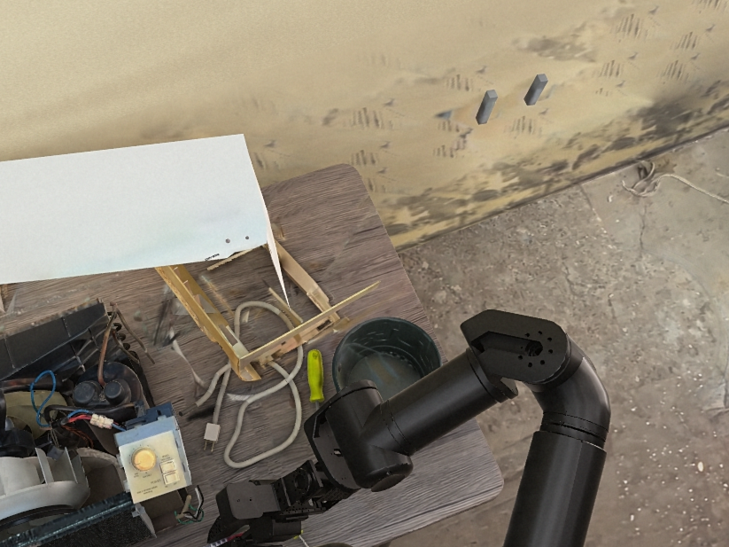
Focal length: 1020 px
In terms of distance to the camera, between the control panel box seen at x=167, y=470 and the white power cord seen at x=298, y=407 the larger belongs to the white power cord.
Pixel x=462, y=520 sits 2.3 m from the camera.
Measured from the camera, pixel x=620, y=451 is 2.4 m away.
